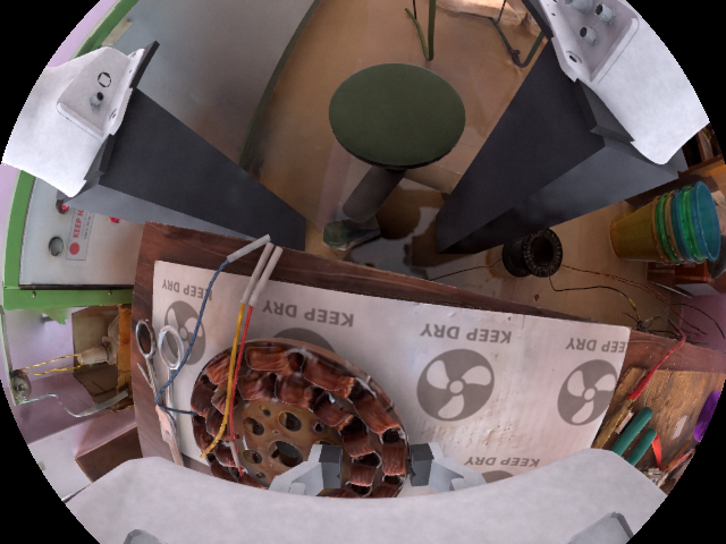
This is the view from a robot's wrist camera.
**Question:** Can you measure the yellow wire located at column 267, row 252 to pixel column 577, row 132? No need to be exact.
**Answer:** Somewhere around 26 cm.

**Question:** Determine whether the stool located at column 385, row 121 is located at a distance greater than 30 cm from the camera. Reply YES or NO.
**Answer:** YES

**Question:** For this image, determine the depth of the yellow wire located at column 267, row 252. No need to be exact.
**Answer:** The yellow wire located at column 267, row 252 sits about 12 cm away.

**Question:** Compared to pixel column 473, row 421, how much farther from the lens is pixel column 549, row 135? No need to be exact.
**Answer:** 8 cm farther.

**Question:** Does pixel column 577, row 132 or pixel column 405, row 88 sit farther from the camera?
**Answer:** The farther one is pixel column 405, row 88.

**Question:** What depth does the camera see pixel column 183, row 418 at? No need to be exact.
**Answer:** Somewhere near 14 cm.

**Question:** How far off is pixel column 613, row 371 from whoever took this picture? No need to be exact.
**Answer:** Roughly 9 cm from the viewpoint.

